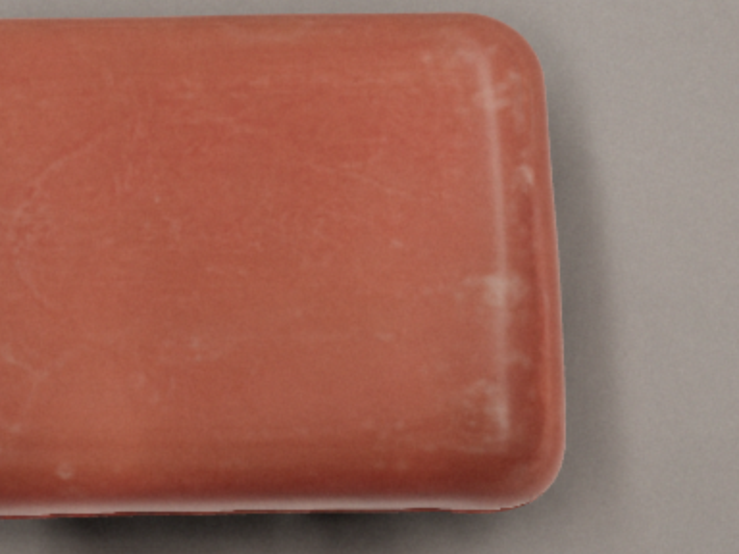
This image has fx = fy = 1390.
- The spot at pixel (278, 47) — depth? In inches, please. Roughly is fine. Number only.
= 6
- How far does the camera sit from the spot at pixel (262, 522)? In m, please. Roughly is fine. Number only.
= 0.16
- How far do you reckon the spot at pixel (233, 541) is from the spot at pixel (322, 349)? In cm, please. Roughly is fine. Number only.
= 4
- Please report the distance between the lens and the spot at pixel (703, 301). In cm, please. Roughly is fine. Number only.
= 17
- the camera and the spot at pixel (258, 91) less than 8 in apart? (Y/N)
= Y
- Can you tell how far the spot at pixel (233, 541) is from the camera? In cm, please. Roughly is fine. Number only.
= 16
